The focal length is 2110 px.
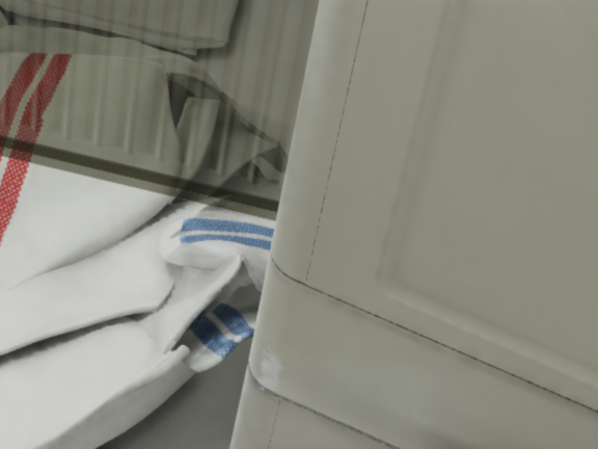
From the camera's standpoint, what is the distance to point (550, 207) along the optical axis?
652 millimetres

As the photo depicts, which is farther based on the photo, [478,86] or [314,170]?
[314,170]

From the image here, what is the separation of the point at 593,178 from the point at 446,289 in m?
0.080

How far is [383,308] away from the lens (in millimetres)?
712

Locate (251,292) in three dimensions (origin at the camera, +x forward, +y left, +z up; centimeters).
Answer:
(109.4, 2.4, -3.5)

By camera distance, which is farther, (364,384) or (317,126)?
(364,384)

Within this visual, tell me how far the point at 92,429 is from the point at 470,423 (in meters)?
0.344

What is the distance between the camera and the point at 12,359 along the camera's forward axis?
1017 millimetres

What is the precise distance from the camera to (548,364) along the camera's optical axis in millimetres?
697

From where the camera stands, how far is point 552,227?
0.657 meters

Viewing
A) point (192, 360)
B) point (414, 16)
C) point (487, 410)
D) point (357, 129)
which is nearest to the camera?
point (414, 16)

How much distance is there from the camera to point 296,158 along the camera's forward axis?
68.6 centimetres

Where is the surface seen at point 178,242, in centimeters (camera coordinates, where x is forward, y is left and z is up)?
(104.1, 6.0, -0.9)

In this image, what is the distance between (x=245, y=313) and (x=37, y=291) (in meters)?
0.104

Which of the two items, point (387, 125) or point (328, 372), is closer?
point (387, 125)

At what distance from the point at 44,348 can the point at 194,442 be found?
4.01 inches

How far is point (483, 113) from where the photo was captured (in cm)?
63.8

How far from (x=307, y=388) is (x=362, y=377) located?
26mm

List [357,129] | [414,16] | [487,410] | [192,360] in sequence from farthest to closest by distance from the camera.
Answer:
1. [192,360]
2. [487,410]
3. [357,129]
4. [414,16]

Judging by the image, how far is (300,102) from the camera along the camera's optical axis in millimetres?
674

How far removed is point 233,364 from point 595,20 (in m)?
0.546

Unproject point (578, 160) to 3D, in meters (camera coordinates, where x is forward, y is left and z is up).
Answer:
(0.635, -0.084, 0.019)

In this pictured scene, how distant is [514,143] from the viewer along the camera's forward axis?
0.641 meters
